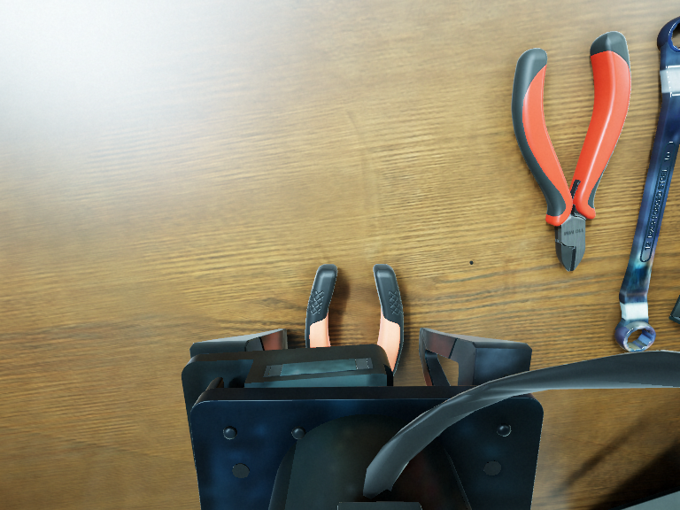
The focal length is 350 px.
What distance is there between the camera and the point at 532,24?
163 mm

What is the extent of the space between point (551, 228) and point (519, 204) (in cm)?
2.3

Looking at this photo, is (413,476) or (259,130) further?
(259,130)

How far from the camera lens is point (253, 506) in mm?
109

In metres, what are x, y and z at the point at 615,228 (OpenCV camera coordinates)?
(0.149, -0.014, 0.190)

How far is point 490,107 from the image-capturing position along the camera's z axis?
0.567 ft

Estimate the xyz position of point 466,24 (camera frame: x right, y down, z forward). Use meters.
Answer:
(0.058, -0.106, 0.163)

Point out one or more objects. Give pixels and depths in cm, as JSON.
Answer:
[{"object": "small red pliers", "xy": [564, 202], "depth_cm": 17.4}, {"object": "wrench", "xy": [667, 130], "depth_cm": 16.7}]

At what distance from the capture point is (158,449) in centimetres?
23.1

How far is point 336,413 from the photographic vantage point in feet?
0.33

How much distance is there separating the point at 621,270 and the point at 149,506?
33.7 cm

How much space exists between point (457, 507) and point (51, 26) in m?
0.24

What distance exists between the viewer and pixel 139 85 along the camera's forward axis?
0.556ft

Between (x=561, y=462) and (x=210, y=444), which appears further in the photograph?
(x=561, y=462)

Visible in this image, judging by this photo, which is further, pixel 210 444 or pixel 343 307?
pixel 343 307

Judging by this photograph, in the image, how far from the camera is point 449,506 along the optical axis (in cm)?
7.8

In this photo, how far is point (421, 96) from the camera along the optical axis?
0.17m

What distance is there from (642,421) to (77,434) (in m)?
0.36
